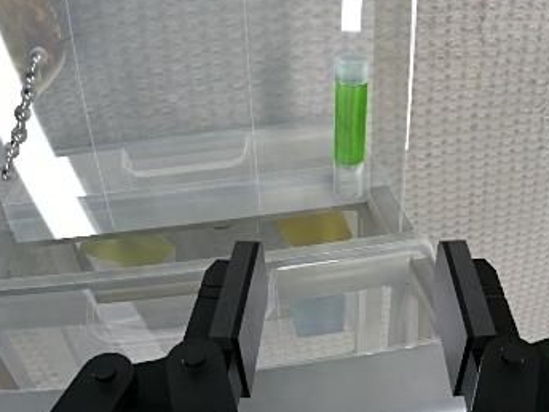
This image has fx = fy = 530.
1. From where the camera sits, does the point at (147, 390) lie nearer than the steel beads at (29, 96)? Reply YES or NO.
YES.
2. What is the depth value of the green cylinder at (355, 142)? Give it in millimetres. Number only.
237
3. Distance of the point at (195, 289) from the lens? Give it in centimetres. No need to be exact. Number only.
21
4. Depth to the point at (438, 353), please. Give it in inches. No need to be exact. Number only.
7
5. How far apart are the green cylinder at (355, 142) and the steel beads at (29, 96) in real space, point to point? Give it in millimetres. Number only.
148
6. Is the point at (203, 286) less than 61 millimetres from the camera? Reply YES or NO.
NO.
